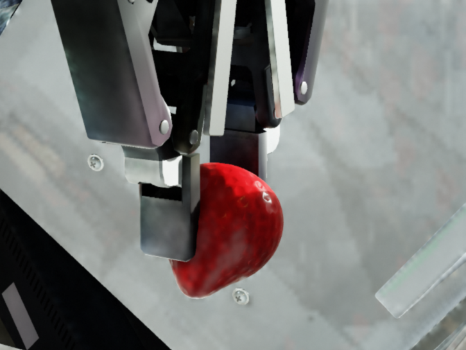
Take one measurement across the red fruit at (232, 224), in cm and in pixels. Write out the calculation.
Real span ≈ 4.6 cm
Opposite edges: (208, 296), (250, 172)
Span in pixels = √((250 - 208)² + (296 - 172)²) = 131 px
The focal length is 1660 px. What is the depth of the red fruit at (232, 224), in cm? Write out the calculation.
Depth = focal length · real span / span in pixels = 1660 · 4.6 / 131 = 58.3 cm
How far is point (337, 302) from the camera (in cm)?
78.8
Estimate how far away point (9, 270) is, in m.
1.784
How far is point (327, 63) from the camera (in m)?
0.737
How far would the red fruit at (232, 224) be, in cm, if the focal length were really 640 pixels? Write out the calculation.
Depth = focal length · real span / span in pixels = 640 · 4.6 / 131 = 22.5 cm
